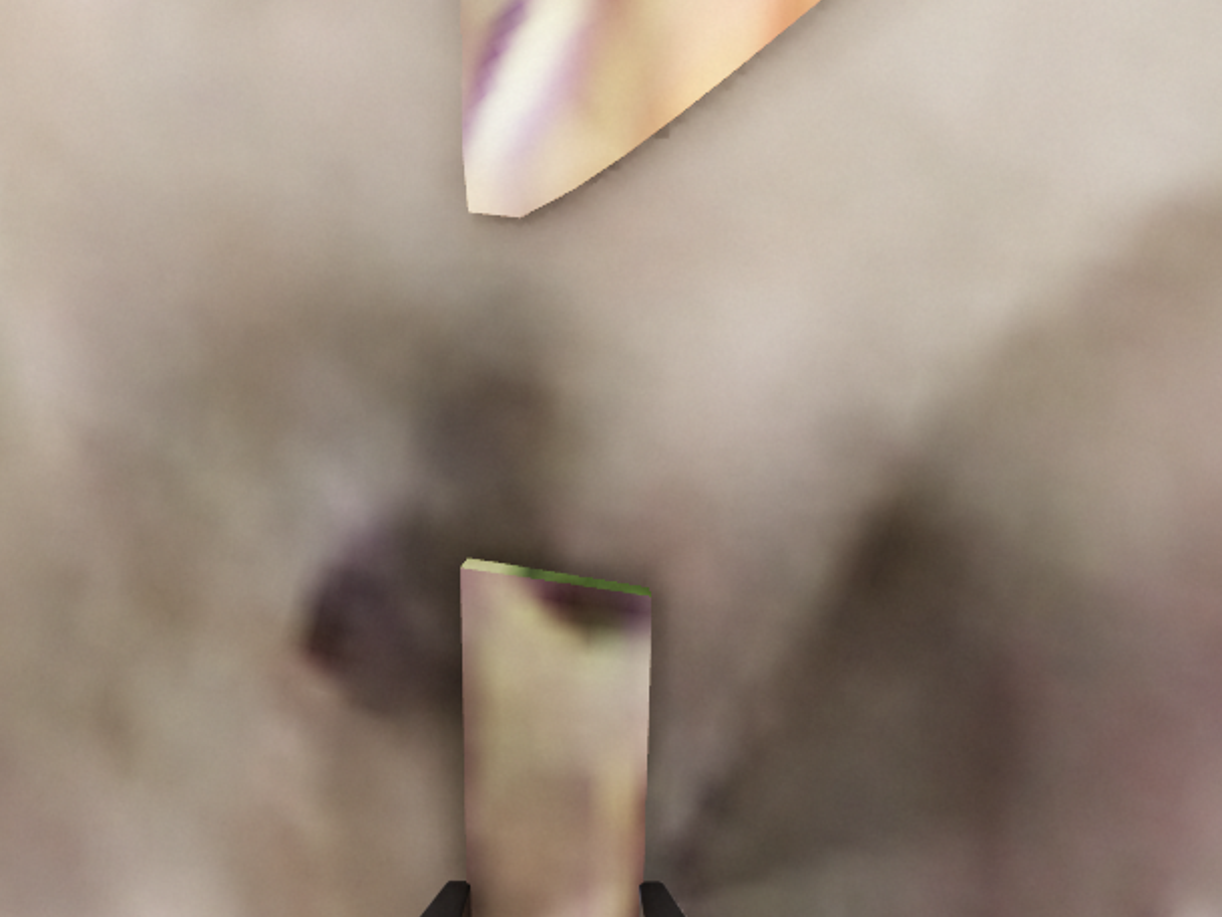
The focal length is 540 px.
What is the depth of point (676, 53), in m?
0.07
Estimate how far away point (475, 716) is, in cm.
8.7
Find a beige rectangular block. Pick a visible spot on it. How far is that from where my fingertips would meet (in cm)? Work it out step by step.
Where the fingertips would meet: at (545, 908), depth ≈ 9.2 cm
Beige rectangular block: at (545, 739), depth ≈ 8.8 cm
Ahead = object depth − fingertip depth = 8.8 − 9.2 = -0.4 cm
Right of the fingertips ≈ 0.0 cm
Down from the fingertips ≈ -3.1 cm
Distance = √(ahead² + right² + down²) = √((-0.4)² + 0.0² + (-3.1)²) = 3.1 cm
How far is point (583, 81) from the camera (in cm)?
7.4
